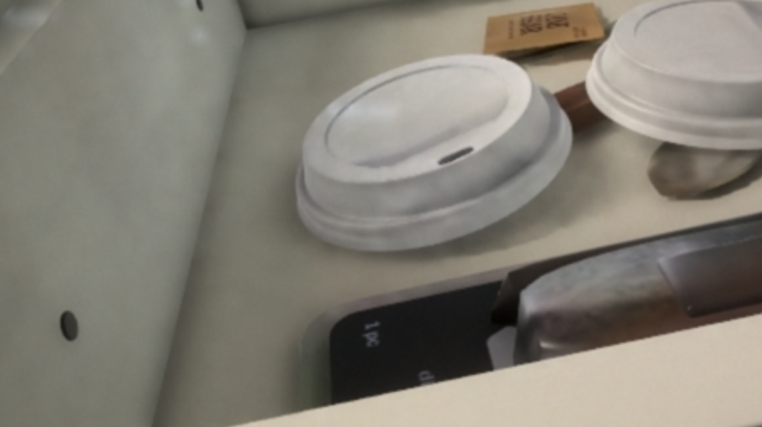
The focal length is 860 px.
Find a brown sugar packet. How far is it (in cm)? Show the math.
Position in the image: (508, 27)
Endpoints: (484, 36), (598, 19)
Apparent size = √((598 - 484)² + (36 - 19)²) = 115 px
Physical size ≈ 5.0 cm
Depth = focal length · physical size / apparent size = 860 · 5.0 / 115 = 37.4 cm
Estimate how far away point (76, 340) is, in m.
0.174
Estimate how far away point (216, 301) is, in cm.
24.4
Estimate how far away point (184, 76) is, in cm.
29.8
